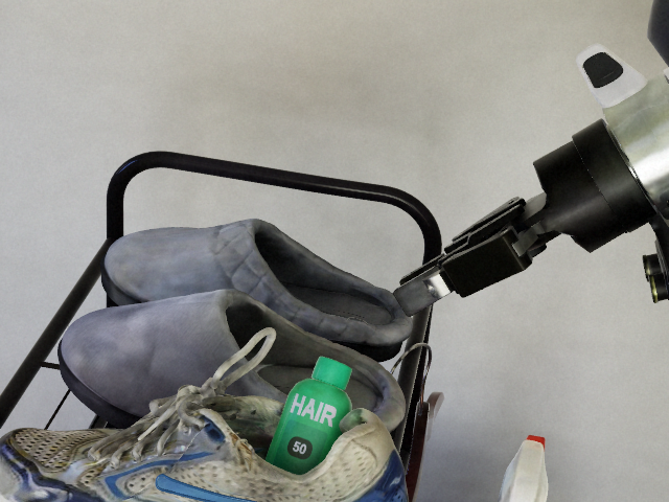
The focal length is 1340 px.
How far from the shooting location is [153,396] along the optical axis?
3.133 feet

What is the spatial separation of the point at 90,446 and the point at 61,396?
88.7 centimetres

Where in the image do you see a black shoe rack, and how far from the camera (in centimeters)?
(133, 169), 116.3 centimeters

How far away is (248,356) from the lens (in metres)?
1.017

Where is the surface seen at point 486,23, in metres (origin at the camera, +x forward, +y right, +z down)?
(1.371, 0.156, -0.233)

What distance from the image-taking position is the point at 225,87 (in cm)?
145.9

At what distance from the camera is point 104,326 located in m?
0.982

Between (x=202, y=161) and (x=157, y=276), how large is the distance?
12.3 centimetres

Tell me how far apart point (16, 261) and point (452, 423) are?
560 millimetres

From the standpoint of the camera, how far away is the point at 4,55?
1491mm

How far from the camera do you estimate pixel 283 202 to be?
1.512 metres

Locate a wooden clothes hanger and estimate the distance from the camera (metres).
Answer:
(420, 430), 1.117 metres

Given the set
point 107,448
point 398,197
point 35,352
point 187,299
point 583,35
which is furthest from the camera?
point 583,35

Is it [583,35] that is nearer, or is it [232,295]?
[232,295]

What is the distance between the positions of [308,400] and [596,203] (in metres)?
0.233

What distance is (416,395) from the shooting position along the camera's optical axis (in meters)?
1.227

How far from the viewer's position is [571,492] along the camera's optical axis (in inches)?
63.97

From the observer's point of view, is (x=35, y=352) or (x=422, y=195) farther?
(x=422, y=195)

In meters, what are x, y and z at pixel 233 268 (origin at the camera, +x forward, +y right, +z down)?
(1.060, -0.080, 0.014)
